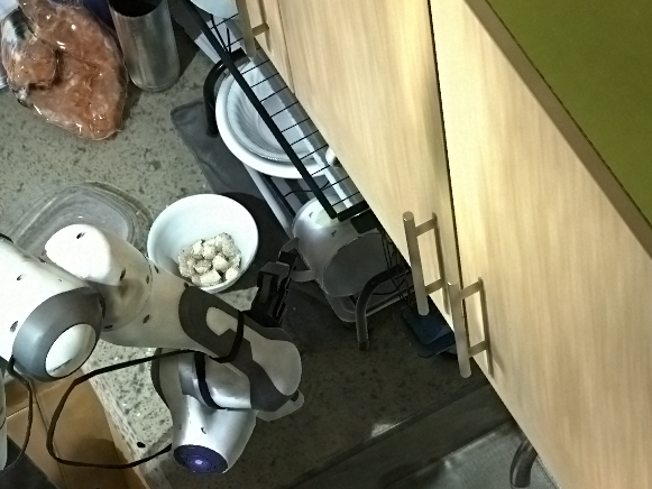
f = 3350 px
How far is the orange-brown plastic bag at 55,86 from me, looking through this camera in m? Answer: 4.58 m
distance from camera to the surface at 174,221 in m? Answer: 4.45 m
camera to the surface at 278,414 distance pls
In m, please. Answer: 4.19 m
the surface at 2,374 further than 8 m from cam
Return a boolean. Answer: false
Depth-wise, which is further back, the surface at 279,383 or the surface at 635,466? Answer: the surface at 279,383
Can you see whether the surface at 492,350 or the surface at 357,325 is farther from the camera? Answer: the surface at 357,325
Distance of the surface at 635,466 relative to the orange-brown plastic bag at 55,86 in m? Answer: 1.55 m
